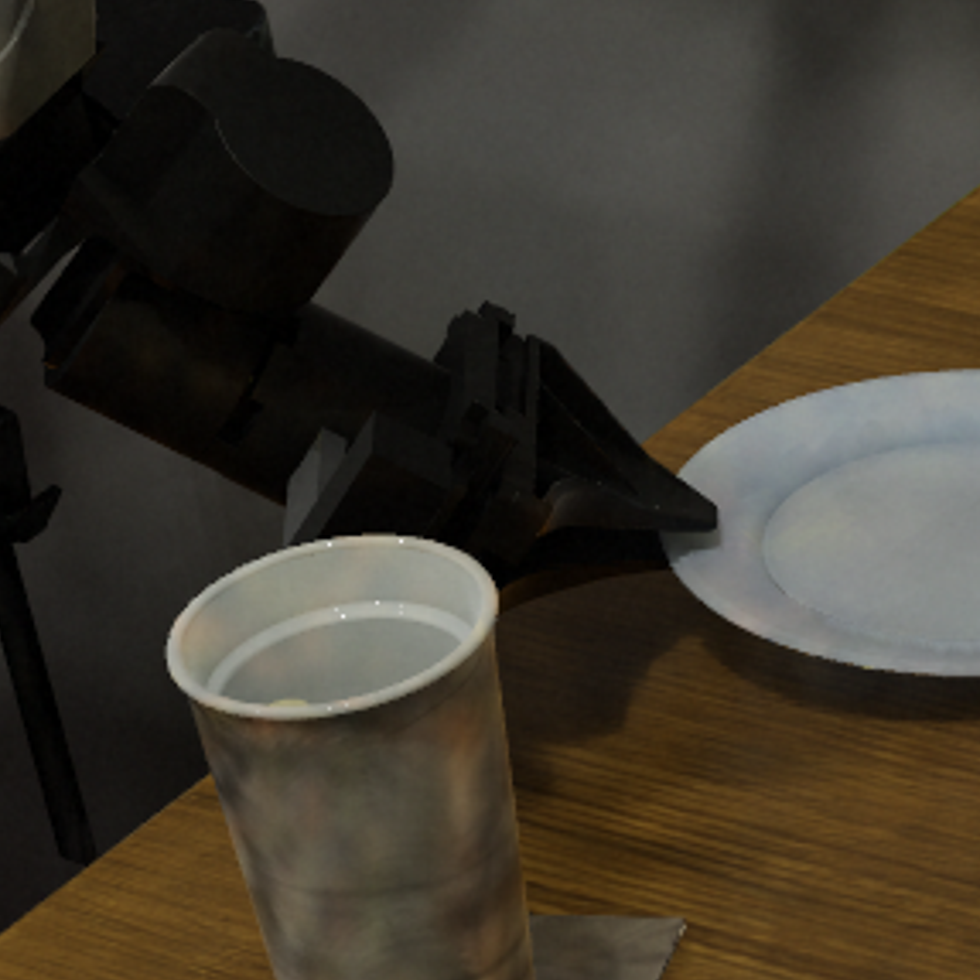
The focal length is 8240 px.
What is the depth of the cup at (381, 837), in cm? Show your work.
True size ≈ 7.7 cm
Endpoints: (235, 852), (518, 824)
Size in pixels = √((518 − 235)² + (852 − 824)²) = 284 px
Distance = focal length × true size / size in pixels = 8240 × 7.7 / 284 = 223.4 cm
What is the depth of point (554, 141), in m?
2.888
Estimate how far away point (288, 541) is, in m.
2.330
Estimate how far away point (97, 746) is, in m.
3.217
